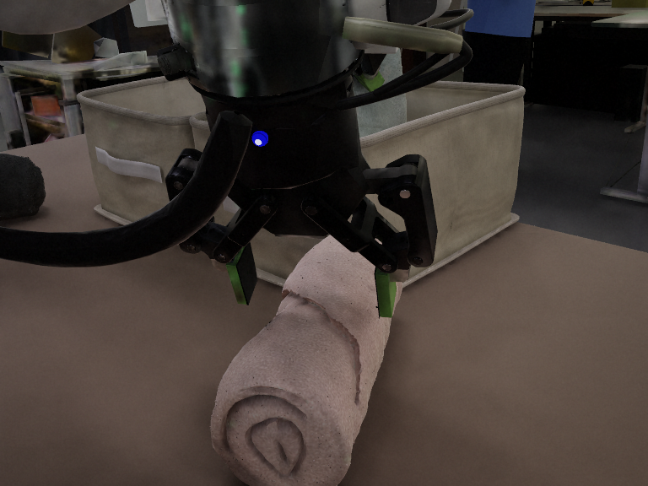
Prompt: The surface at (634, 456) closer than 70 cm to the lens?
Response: yes

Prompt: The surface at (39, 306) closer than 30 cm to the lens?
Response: no

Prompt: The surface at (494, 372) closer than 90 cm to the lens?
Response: yes

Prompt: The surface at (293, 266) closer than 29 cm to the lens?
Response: no

